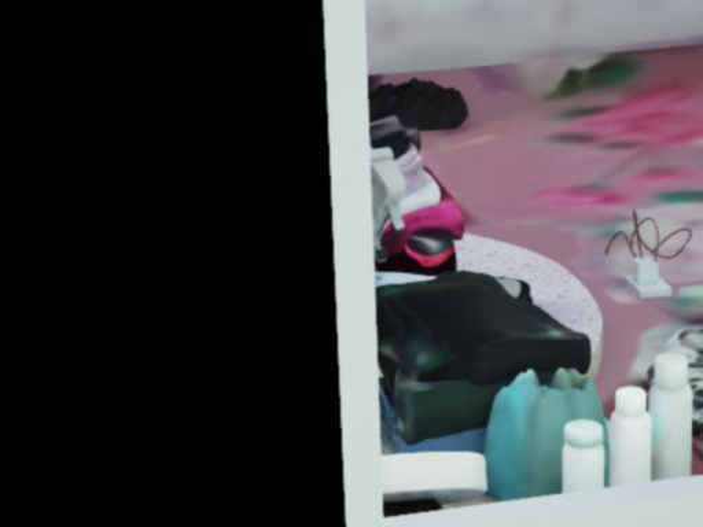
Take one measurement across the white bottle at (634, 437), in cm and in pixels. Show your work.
Actual span ≈ 5.8 cm
Opposite edges: (609, 437), (650, 437)
Span in the image = 650 - 609 = 41 px
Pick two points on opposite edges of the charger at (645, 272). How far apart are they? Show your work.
Actual span ≈ 9.0 cm
Opposite edges: (644, 256), (648, 297)
Span in the image = sqrt((648 - 644)^2 + (297 - 256)^2) = 41 px
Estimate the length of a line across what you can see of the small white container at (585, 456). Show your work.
Actual span ≈ 5.8 cm
Opposite edges: (562, 456), (603, 456)
Span in the image = 603 - 562 = 41 px
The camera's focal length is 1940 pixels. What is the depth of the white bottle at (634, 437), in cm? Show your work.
Depth = focal length * actual span / span in the image = 1940 * 5.8 / 41 = 274.4 cm
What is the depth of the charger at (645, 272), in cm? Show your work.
Depth = focal length * actual span / span in the image = 1940 * 9.0 / 41 = 425.9 cm
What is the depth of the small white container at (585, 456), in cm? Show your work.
Depth = focal length * actual span / span in the image = 1940 * 5.8 / 41 = 274.4 cm
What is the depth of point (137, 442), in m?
2.286
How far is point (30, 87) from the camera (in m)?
2.125
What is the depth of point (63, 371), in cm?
223.8
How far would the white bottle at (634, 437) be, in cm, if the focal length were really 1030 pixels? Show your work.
Depth = focal length * actual span / span in the image = 1030 * 5.8 / 41 = 145.7 cm
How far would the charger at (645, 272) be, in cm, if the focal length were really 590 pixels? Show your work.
Depth = focal length * actual span / span in the image = 590 * 9.0 / 41 = 129.5 cm
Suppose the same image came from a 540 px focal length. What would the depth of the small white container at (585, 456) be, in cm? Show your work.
Depth = focal length * actual span / span in the image = 540 * 5.8 / 41 = 76.4 cm
